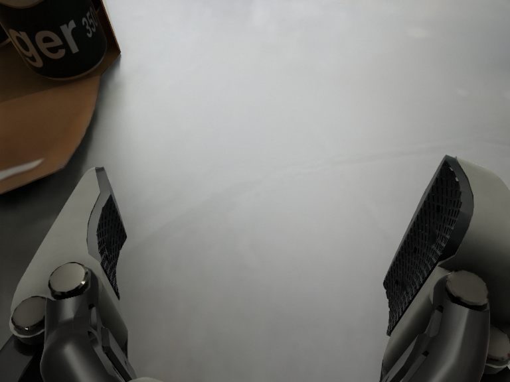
> Left/right offset of the surface at (419, 85) with respect to the end effector? Roughly is fine. Spell it out.
Right ten centimetres
> Left/right offset of the surface at (505, 62) with respect to the end effector? Roughly is fine. Spell it out.
Right seventeen centimetres
> Left/right offset of the surface at (202, 84) with respect to the end effector? Roughly is fine. Spell it out.
Left five centimetres
> how far ahead of the gripper tips is the surface at (202, 84) along its axis
Roughly is fine. Spell it out.
Fourteen centimetres
> How far forward is the surface at (419, 85), measured from the fingertips along where the gripper points? Roughly is fine. Spell it out.
Fifteen centimetres
> How much reach is still needed along the approach axis to get level with the surface at (505, 62)? Roughly is fine. Spell it out.
Seventeen centimetres
